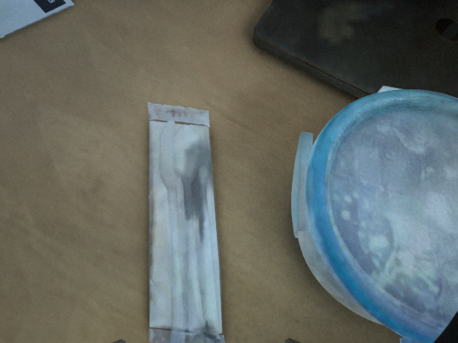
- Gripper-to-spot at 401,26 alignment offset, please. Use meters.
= 0.20 right, 0.15 up
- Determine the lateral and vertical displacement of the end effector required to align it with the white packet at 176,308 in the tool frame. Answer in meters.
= 0.02 left, 0.04 down
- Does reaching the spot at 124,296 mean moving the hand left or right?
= left
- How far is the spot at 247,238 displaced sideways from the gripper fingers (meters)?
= 0.03 right
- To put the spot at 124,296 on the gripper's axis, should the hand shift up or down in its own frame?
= down
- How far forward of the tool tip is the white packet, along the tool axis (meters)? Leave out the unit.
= 0.06
